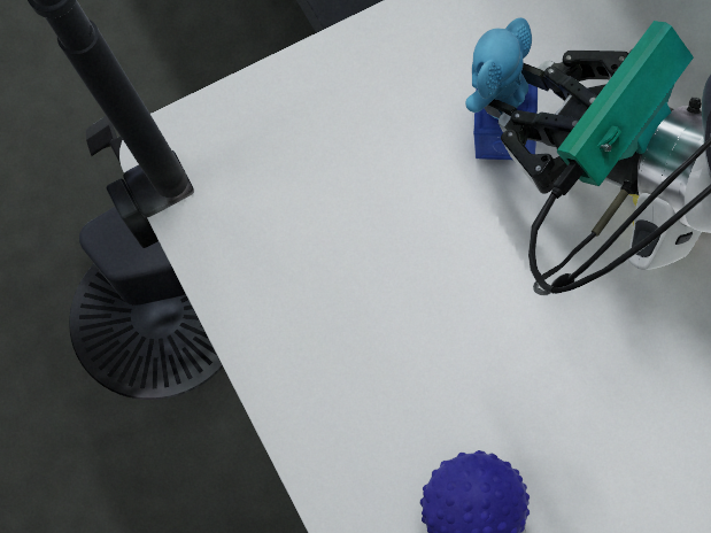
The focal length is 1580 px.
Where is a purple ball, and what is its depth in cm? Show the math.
Position in the image: (461, 520)
Edge pixels: (427, 529), (522, 481)
Size in the image = √((522 − 427)² + (529 − 481)²) = 106 px
True size ≈ 8.4 cm
Depth = focal length × true size / size in the image = 1580 × 8.4 / 106 = 125.2 cm
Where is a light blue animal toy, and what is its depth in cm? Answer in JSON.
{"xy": [492, 62], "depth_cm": 127.4}
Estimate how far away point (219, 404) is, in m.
2.10
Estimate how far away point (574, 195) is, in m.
1.41
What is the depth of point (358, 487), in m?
1.31
